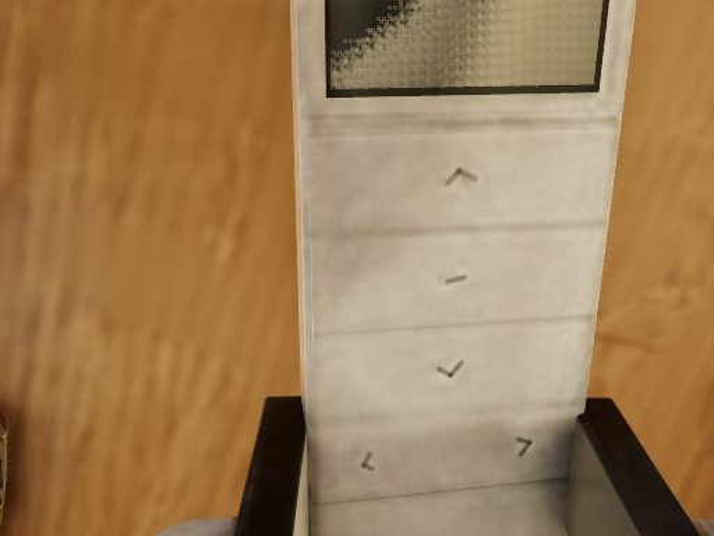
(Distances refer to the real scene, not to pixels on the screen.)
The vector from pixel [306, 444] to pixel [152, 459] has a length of four inches.
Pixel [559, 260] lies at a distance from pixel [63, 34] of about four inches.
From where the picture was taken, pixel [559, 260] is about four inches away.
